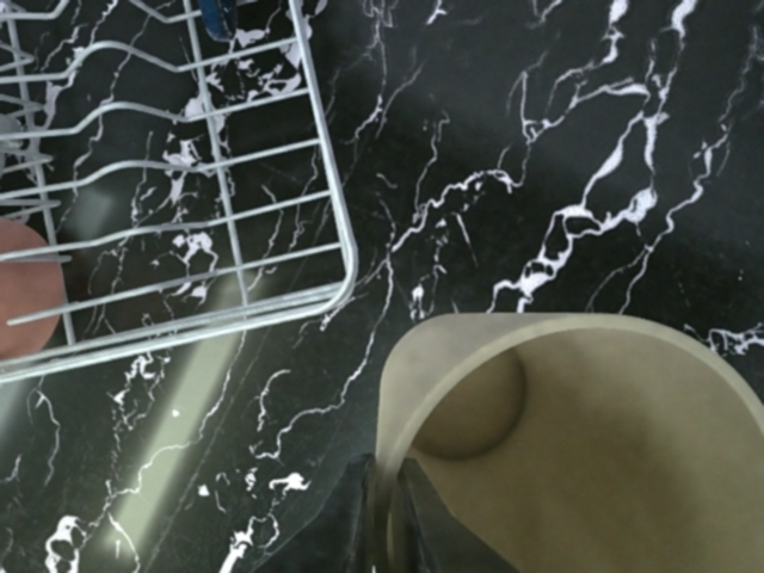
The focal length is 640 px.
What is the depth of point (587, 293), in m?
0.356
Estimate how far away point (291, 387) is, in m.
0.377
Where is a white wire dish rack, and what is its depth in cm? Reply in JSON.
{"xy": [344, 291], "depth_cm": 25.5}
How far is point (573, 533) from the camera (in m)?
0.191
